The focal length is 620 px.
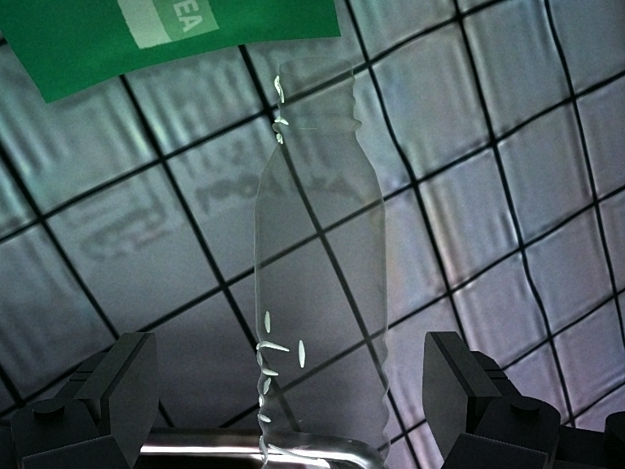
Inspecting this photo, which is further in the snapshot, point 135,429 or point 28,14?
point 28,14

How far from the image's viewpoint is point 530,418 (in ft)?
0.34

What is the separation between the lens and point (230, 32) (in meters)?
0.19

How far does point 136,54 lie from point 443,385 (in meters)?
0.12

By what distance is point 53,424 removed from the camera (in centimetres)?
10.2

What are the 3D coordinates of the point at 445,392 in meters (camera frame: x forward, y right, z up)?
(0.132, 0.028, -0.034)

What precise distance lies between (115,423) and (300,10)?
13.4 centimetres

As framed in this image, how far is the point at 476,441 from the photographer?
0.290ft

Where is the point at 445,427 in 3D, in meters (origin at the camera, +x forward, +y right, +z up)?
(0.132, 0.028, -0.041)

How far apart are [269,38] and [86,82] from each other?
5.6cm

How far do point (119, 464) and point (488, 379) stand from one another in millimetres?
73

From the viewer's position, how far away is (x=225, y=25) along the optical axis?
185 millimetres

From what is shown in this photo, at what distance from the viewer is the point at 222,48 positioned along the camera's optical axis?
0.614 feet

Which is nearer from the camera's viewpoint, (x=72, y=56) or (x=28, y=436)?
(x=28, y=436)

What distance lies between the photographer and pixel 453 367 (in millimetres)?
128

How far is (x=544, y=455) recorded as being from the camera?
0.279ft

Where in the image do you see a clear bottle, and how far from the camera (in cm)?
(314,254), 17.2 cm
